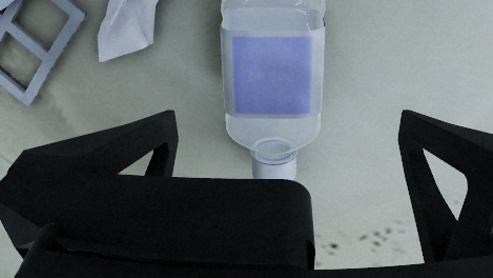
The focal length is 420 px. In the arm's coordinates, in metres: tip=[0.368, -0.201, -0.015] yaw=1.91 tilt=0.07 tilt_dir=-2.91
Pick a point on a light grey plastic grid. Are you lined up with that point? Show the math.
Light grey plastic grid: pixel (38, 50)
Where the gripper would land: (286, 81)
Gap right in the picture: about -0.163 m
Gap up in the picture: about 0.006 m
Picture right, in the arm's axes = (cos(yaw), sin(yaw)) = (cos(1.91), sin(1.91)) = (-0.333, 0.943)
Picture up, in the arm's axes = (-sin(yaw), cos(yaw)) = (-0.943, -0.333)
Move = gap right * picture right + gap up * picture up = -0.163 * (-0.333, 0.943) + 0.006 * (-0.943, -0.333) = (0.049, -0.156) m
Target = tip + move = (0.368, -0.201) + (0.049, -0.156) = (0.417, -0.357) m
Distance to move = sqrt(0.049^2 + (-0.156)^2) = 0.164 m
Lined up (within 0.02 m)? 0.164 >= 0.02, so no
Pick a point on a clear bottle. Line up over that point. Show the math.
Clear bottle: pixel (284, 100)
Where the gripper would land: (286, 81)
Gap right in the picture: about -0.001 m
Gap up in the picture: about -0.010 m
Picture right, in the arm's axes = (cos(yaw), sin(yaw)) = (cos(1.91), sin(1.91)) = (-0.333, 0.943)
Picture up, in the arm's axes = (-sin(yaw), cos(yaw)) = (-0.943, -0.333)
Move = gap right * picture right + gap up * picture up = -0.001 * (-0.333, 0.943) + (-0.010) * (-0.943, -0.333) = (0.010, 0.002) m
Target = tip + move = (0.368, -0.201) + (0.010, 0.002) = (0.378, -0.199) m
Distance to move = sqrt(0.010^2 + 0.002^2) = 0.010 m
Lined up already (within 0.02 m)? 0.010 < 0.02, so yes
